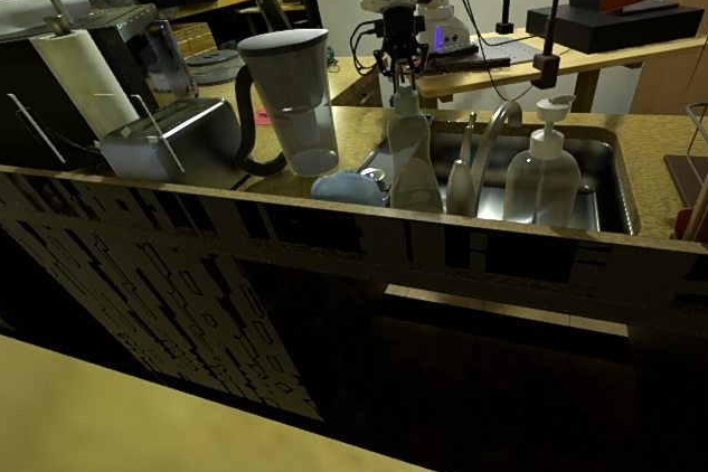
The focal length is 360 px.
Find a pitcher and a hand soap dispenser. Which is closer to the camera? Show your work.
Pitcher: pixel (293, 103), depth: about 68.4 cm
Hand soap dispenser: pixel (550, 173), depth: about 44.7 cm
Depths: 44.7 < 68.4
Closer: hand soap dispenser
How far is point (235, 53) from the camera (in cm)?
149.3
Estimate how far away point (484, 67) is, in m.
1.255
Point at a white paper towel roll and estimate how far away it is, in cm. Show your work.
Location: (85, 74)
Opposite edges: (62, 87), (103, 58)
Apparent size = sqrt((103 - 62)^2 + (87 - 58)^2) = 50 px
Real size: about 9.9 cm
Distance from the camera = focal length * real size / apparent size = 360 * 9.9 / 50 = 71.3 cm
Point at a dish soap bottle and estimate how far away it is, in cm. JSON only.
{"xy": [411, 190], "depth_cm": 51.1}
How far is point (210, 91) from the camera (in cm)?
138.8
